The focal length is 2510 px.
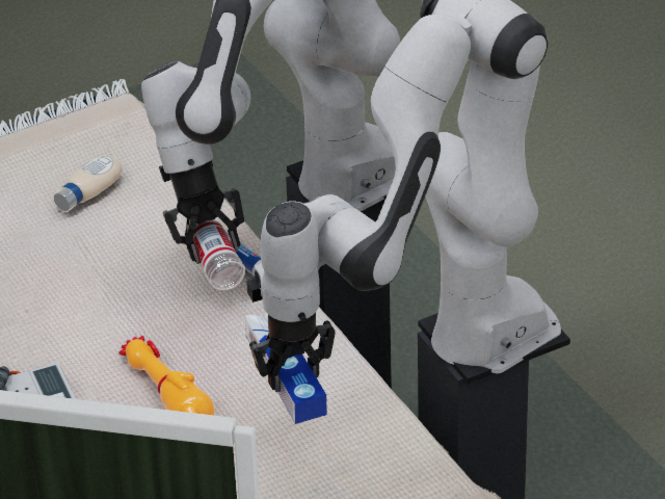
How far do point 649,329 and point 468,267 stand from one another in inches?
53.38

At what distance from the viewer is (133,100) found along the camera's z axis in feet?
16.01

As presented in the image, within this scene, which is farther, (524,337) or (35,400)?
(524,337)

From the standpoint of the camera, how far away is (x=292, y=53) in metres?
4.44

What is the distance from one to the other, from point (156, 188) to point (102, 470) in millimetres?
1818

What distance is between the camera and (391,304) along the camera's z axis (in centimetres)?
549.1

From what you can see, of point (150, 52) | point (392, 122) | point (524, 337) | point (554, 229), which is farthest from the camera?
point (150, 52)

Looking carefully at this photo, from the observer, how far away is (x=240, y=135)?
5.97 meters

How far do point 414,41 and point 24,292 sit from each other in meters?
1.02

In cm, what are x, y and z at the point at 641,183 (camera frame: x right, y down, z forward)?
(71.2, -15.2, 578.9)

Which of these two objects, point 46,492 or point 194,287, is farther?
point 194,287

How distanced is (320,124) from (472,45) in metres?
0.71

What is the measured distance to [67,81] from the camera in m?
6.16

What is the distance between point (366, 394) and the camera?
13.856 ft

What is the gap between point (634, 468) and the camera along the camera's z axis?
508.2cm

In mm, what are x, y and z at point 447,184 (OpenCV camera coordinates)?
(186, -105, 4066)

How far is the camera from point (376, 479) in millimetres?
4068
